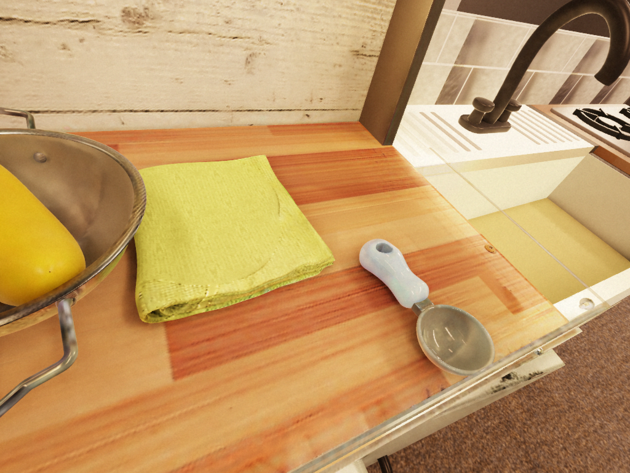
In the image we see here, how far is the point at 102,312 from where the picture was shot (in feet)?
0.457

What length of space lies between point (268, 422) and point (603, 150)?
1.758ft

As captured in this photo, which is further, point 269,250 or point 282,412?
point 269,250

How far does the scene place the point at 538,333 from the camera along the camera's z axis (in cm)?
18.0

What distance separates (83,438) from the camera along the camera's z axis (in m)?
0.109

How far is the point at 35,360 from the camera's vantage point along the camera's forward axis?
0.122m

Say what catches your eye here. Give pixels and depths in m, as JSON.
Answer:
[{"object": "green cloth", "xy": [245, 246], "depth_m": 0.173}, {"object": "scoop", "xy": [460, 341], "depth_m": 0.159}]

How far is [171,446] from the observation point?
0.367 feet

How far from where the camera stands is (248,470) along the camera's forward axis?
112mm

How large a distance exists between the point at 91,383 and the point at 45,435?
0.061ft

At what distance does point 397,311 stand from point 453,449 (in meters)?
0.624

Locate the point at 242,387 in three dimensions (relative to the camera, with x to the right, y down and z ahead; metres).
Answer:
(-0.030, 0.062, 0.130)

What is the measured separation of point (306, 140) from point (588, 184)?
1.355 ft

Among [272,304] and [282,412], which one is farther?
[272,304]

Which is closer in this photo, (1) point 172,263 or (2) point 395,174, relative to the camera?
(1) point 172,263

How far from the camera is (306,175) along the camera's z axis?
0.790ft

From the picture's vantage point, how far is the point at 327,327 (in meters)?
0.156

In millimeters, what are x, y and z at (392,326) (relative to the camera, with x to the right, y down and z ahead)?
(40, 47, 164)
